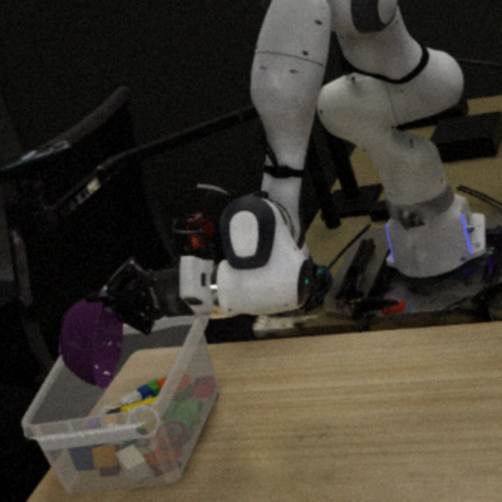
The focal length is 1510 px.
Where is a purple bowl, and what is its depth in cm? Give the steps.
Location: (85, 359)
Edge pixels: (82, 380), (98, 302)
Size in the image = √((98 − 82)² + (380 − 302)²) = 80 px
True size ≈ 12.7 cm
Depth = focal length × true size ÷ size in the image = 1510 × 12.7 ÷ 80 = 239.7 cm
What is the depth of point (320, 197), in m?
3.081
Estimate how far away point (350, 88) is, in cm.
259.9
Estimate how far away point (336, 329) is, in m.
2.765
